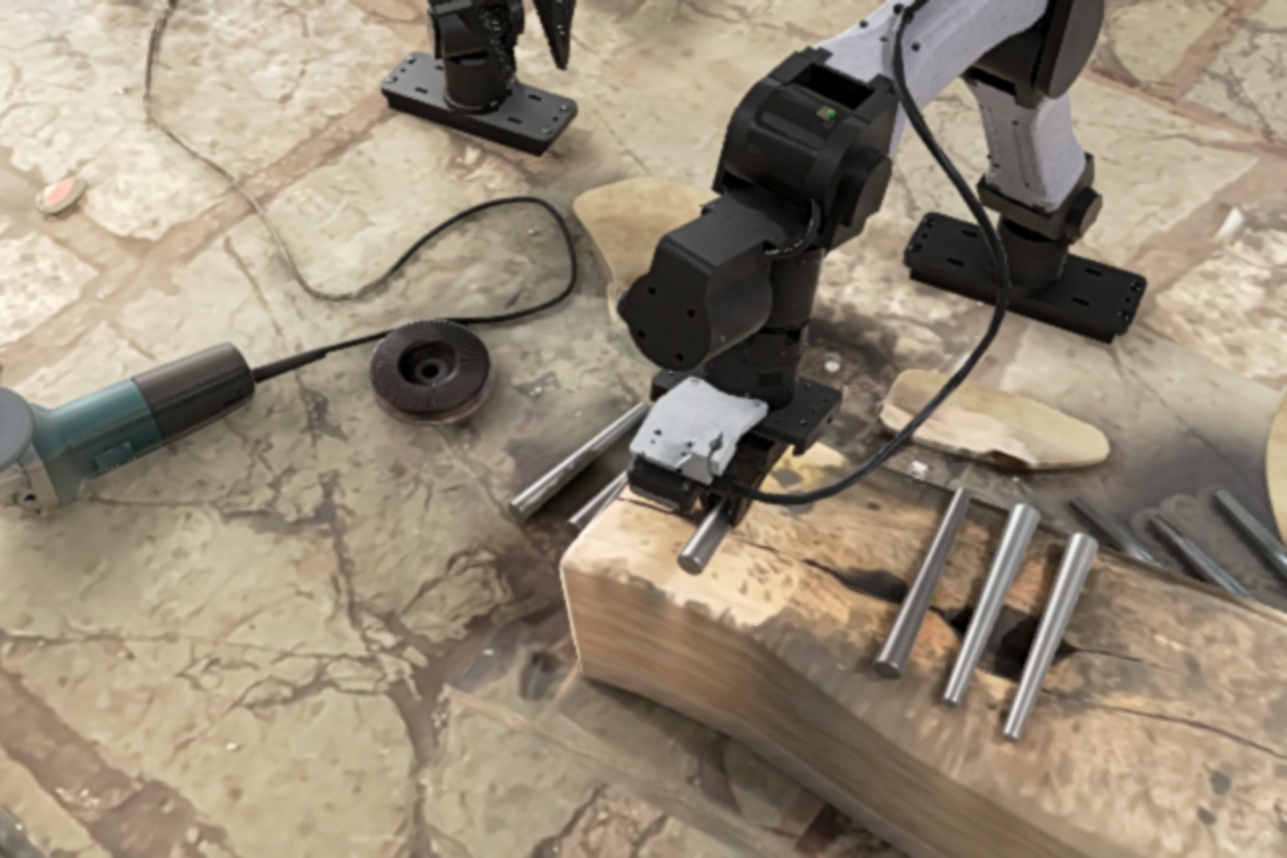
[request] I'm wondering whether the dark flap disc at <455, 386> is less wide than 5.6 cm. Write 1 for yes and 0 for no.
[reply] 0
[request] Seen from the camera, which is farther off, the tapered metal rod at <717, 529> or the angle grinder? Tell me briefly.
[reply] The angle grinder, I'd say.
